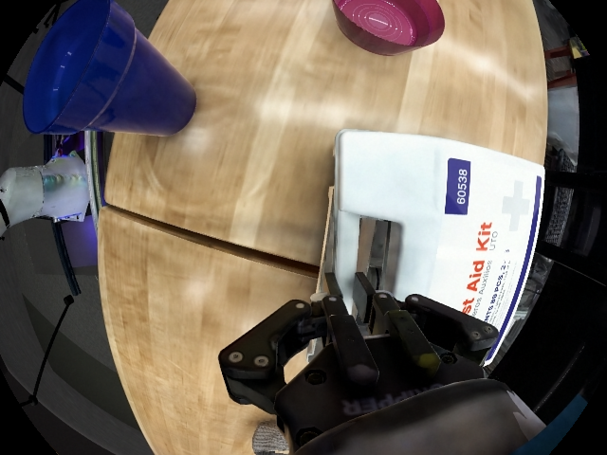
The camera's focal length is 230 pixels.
farther item, pixel (163, 312) vs the blue cup at pixel (122, 96):
pixel (163, 312)
pixel (106, 292) range from camera:
0.237 m
pixel (466, 71) observed depth:
0.187 m
pixel (342, 309) depth:
0.110 m
